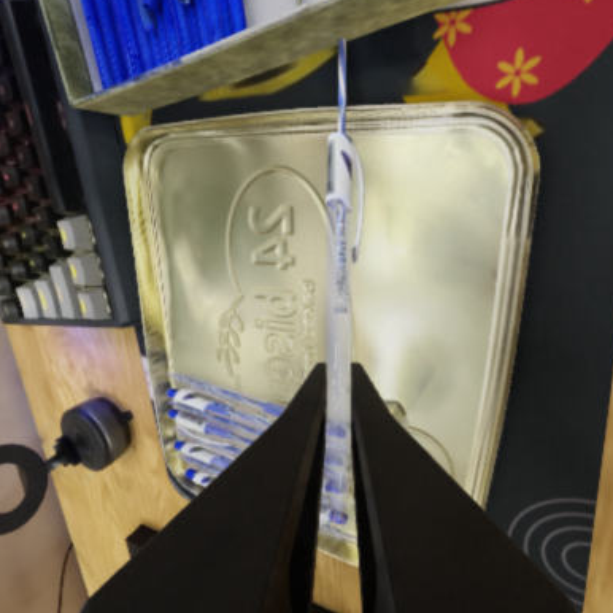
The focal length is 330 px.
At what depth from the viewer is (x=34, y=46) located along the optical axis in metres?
0.199

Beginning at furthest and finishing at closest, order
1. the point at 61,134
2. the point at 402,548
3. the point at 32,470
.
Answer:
the point at 32,470 > the point at 61,134 > the point at 402,548

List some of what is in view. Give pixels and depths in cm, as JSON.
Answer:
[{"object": "pen", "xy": [337, 235], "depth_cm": 11.2}, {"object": "black phone holder", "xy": [104, 442], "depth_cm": 30.0}, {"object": "blue cylinder", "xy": [218, 32], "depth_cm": 15.2}]

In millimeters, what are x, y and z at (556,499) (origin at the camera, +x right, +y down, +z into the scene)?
(127, 94, 154)

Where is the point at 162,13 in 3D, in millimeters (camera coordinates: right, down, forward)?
(-70, -153, 170)

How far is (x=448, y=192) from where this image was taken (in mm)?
133

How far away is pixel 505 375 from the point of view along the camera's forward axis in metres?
0.135

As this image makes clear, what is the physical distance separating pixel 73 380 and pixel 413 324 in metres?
0.331

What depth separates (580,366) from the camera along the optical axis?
13.1 centimetres

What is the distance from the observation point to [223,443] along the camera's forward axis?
24.4 cm

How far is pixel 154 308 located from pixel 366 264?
0.521 ft

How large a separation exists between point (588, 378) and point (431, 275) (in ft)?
0.265

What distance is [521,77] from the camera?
110mm

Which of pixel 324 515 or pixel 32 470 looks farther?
pixel 32 470

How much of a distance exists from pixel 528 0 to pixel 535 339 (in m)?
0.134

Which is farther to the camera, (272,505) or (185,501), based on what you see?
(185,501)

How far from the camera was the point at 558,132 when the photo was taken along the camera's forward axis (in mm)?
110

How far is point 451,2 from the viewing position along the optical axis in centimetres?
11.3
